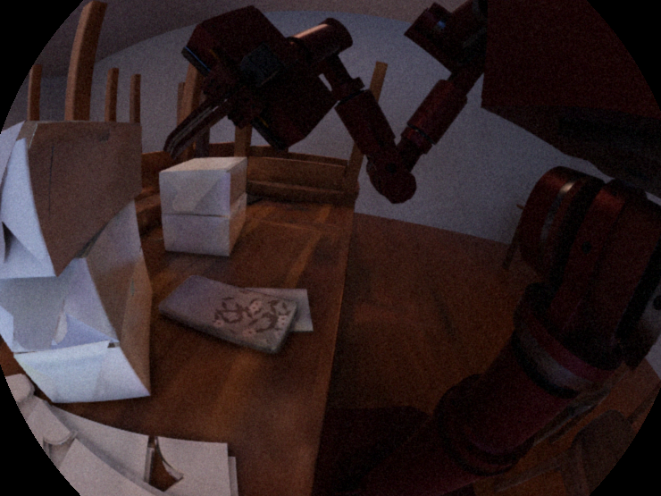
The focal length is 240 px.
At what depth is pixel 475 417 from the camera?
0.173 m

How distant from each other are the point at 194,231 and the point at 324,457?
0.644 m

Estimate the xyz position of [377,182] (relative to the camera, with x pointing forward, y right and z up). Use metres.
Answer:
(0.446, 0.089, 0.124)

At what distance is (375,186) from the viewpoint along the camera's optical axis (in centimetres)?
46.7

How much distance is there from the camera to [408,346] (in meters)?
1.223

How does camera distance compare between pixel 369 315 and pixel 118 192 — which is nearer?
pixel 118 192

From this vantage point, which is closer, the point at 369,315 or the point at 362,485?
the point at 362,485

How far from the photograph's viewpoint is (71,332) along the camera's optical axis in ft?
0.296

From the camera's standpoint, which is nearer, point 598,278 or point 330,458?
point 598,278

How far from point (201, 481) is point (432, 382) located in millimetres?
1192

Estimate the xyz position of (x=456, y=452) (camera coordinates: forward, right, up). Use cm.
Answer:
(16.6, 13.0, -21.3)

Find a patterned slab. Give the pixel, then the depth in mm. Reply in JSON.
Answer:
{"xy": [267, 322], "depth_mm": 247}

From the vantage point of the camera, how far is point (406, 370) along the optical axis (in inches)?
42.05

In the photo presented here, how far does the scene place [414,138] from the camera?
407 mm

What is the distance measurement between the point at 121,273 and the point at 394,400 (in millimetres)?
1096

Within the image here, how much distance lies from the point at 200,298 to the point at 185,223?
0.480 ft

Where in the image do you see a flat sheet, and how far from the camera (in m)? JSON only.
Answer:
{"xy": [206, 457], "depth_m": 0.114}

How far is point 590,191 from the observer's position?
10.9 centimetres

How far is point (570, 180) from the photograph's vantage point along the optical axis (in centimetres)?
11.9
